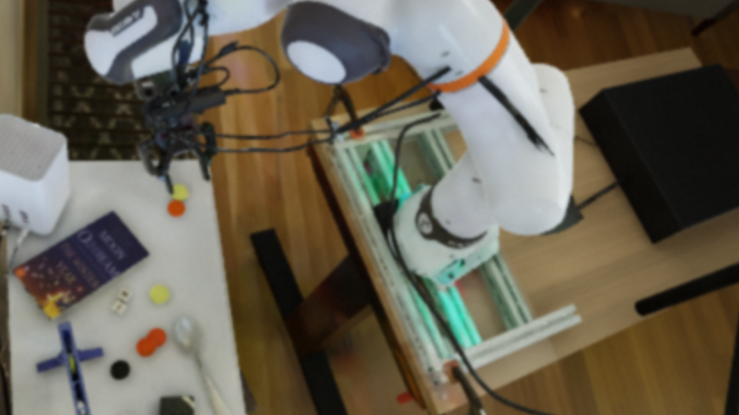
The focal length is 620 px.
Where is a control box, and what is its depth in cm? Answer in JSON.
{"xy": [681, 133], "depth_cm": 144.2}
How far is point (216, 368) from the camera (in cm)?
109.5
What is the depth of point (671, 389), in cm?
221.7
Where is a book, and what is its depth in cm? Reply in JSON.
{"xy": [59, 279], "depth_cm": 103.1}
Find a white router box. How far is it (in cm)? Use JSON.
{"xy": [25, 154], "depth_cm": 90.9}
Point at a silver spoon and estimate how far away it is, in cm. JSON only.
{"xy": [189, 345], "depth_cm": 109.2}
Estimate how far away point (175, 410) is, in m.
1.023
